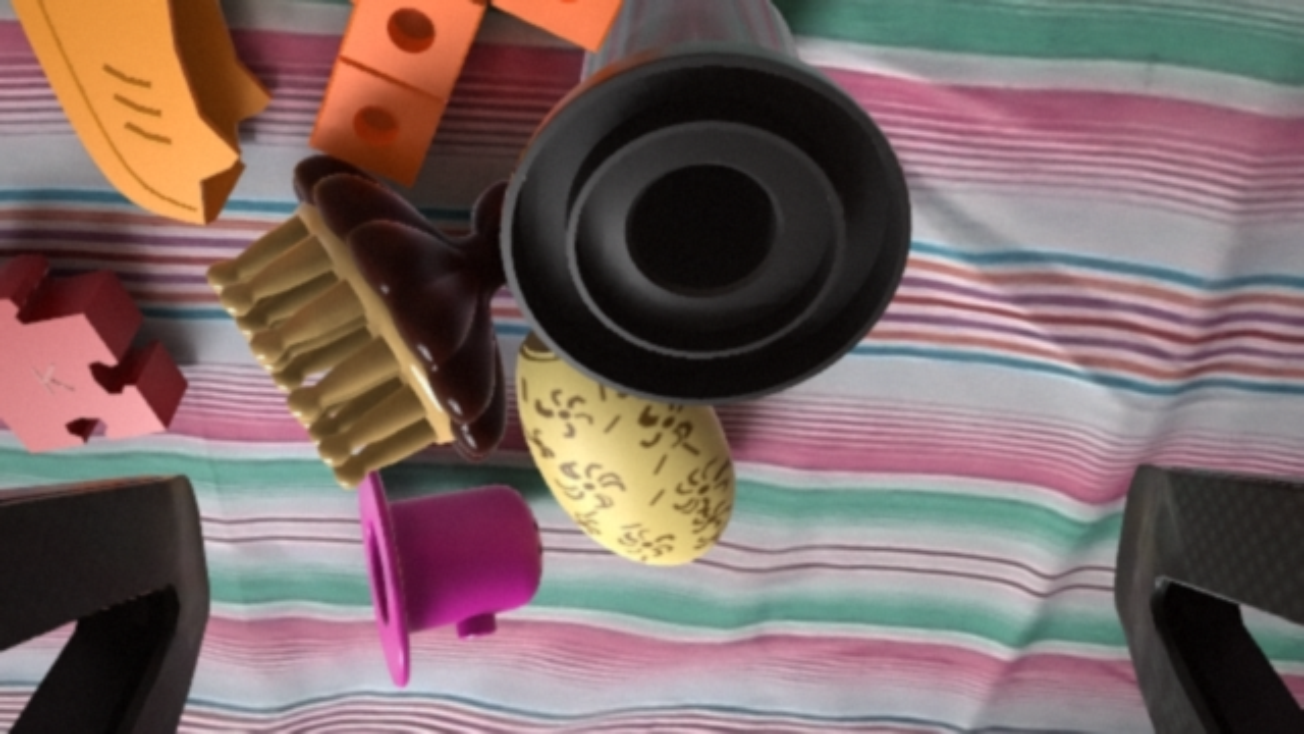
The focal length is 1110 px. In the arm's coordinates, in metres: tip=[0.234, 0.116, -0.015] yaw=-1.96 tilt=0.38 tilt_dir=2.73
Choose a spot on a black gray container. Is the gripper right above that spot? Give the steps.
Black gray container: at (681, 259)
Spot straight below the gripper: (668, 129)
Gap right in the image: about 0.002 m
Gap up in the image: about -0.028 m
Image right, in the arm's axes = (cos(yaw), sin(yaw)) = (cos(-1.96), sin(-1.96)) = (-0.379, -0.925)
Image up, in the arm's axes = (-sin(yaw), cos(yaw)) = (0.925, -0.379)
Move = gap right * image right + gap up * image up = 0.002 * (-0.379, -0.925) + (-0.028) * (0.925, -0.379) = (-0.027, 0.009) m
Goal = tip + move = (0.234, 0.116) + (-0.027, 0.009) = (0.207, 0.125) m
Distance to move = sqrt((-0.027)^2 + 0.009^2) = 0.028 m
Lined up (within 0.02 m)? 0.028 >= 0.02, so no
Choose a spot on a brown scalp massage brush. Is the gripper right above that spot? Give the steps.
Brown scalp massage brush: at (420, 386)
Spot straight below the gripper: (668, 129)
Gap right in the image: about -0.045 m
Gap up in the image: about -0.054 m
Image right, in the arm's axes = (cos(yaw), sin(yaw)) = (cos(-1.96), sin(-1.96)) = (-0.379, -0.925)
Image up, in the arm's axes = (-sin(yaw), cos(yaw)) = (0.925, -0.379)
Move = gap right * image right + gap up * image up = -0.045 * (-0.379, -0.925) + (-0.054) * (0.925, -0.379) = (-0.033, 0.062) m
Goal = tip + move = (0.234, 0.116) + (-0.033, 0.062) = (0.201, 0.178) m
Distance to move = sqrt((-0.033)^2 + 0.062^2) = 0.070 m
Lined up (within 0.02 m)? 0.070 >= 0.02, so no
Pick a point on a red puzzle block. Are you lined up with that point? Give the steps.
Red puzzle block: at (45, 341)
Spot straight below the gripper: (668, 129)
Gap right in the image: about -0.136 m
Gap up in the image: about -0.075 m
Image right, in the arm's axes = (cos(yaw), sin(yaw)) = (cos(-1.96), sin(-1.96)) = (-0.379, -0.925)
Image up, in the arm's axes = (-sin(yaw), cos(yaw)) = (0.925, -0.379)
Move = gap right * image right + gap up * image up = -0.136 * (-0.379, -0.925) + (-0.075) * (0.925, -0.379) = (-0.018, 0.154) m
Goal = tip + move = (0.234, 0.116) + (-0.018, 0.154) = (0.216, 0.270) m
Distance to move = sqrt((-0.018)^2 + 0.154^2) = 0.155 m
Lined up (within 0.02 m)? 0.155 >= 0.02, so no
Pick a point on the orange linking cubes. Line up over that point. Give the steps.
Orange linking cubes: at (398, 127)
Spot straight below the gripper: (668, 129)
Gap right in the image: about -0.051 m
Gap up in the image: about -0.024 m
Image right, in the arm's axes = (cos(yaw), sin(yaw)) = (cos(-1.96), sin(-1.96)) = (-0.379, -0.925)
Image up, in the arm's axes = (-sin(yaw), cos(yaw)) = (0.925, -0.379)
Move = gap right * image right + gap up * image up = -0.051 * (-0.379, -0.925) + (-0.024) * (0.925, -0.379) = (-0.003, 0.056) m
Goal = tip + move = (0.234, 0.116) + (-0.003, 0.056) = (0.231, 0.172) m
Distance to move = sqrt((-0.003)^2 + 0.056^2) = 0.056 m
Lined up already (within 0.02 m)? 0.056 >= 0.02, so no
